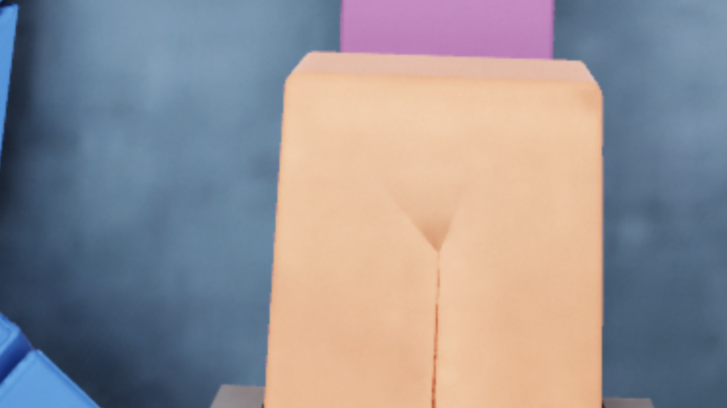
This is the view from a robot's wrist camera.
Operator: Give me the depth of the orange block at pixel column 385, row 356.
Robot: Its depth is about 0.135 meters.
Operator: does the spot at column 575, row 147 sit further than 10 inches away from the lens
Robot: no
